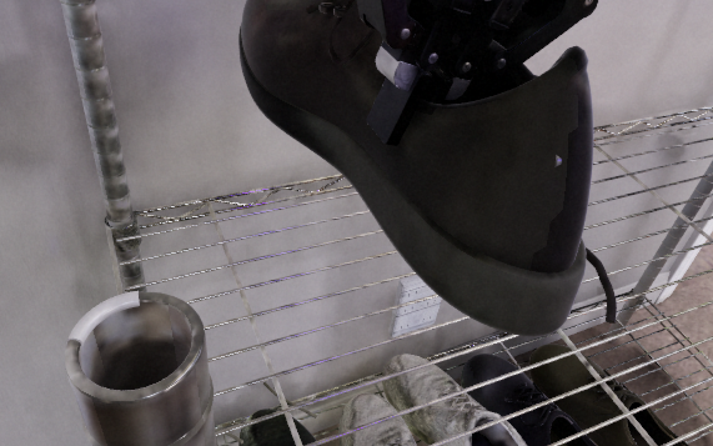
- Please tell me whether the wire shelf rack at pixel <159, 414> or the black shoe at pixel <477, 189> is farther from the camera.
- the black shoe
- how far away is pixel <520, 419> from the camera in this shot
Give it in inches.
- 33 in
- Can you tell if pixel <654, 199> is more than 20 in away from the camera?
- yes
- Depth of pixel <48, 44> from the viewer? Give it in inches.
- 18 in
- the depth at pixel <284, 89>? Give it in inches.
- 14 in
